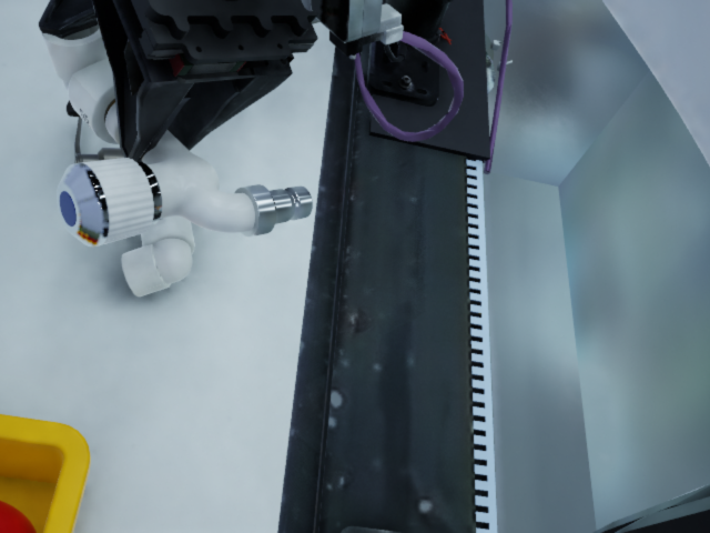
For the log: distance between the white water faucet at (111, 192) and point (59, 262)? [inches]
=> 10.6
Need the farther of the white water faucet at (111, 192) and point (257, 524) from the camera.
=> point (257, 524)
Find which of point (363, 197) and point (249, 207) lies farther from the camera.
=> point (363, 197)
Estimate how far from the lens point (59, 262) is. [inches]
=> 21.1
Tell me how far it is between point (72, 525) and point (363, 197). [inches]
=> 14.0
How far away does point (72, 525) sit from the point where this was shot? [inches]
=> 15.4
Figure out whether point (44, 430) or point (17, 365) is nearer the camera.
=> point (44, 430)
If you stretched a string from point (17, 365) straight to point (44, 430), how long would it be? [inches]
=> 3.8
